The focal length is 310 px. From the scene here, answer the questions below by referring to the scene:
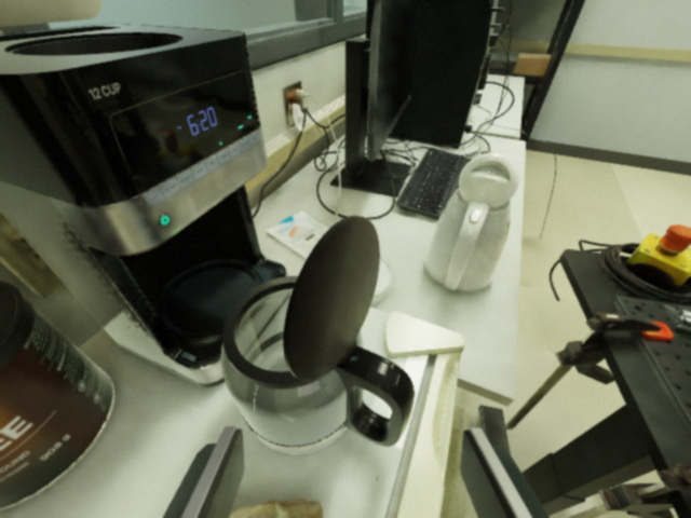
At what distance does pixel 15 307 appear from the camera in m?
0.282

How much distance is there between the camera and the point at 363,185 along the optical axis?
1.034 metres

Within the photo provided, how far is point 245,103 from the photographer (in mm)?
301

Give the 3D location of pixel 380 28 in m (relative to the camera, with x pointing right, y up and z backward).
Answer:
(0.069, 0.455, -0.605)

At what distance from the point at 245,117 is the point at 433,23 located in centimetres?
108.6

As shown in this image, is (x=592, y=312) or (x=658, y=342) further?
(x=592, y=312)

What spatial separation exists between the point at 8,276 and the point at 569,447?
0.998m

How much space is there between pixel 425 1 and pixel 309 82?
0.469 m

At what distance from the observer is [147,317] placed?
33.1cm

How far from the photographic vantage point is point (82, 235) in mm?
244

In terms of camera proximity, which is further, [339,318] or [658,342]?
[658,342]

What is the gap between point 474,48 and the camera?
3.453ft

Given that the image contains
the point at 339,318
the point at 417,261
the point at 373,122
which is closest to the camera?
the point at 339,318

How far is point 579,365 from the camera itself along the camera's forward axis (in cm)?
53.3

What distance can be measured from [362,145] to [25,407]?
97.2 cm

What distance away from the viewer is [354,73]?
2.853 feet

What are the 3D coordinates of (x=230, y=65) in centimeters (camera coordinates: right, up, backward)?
(-10.2, 17.2, -27.1)
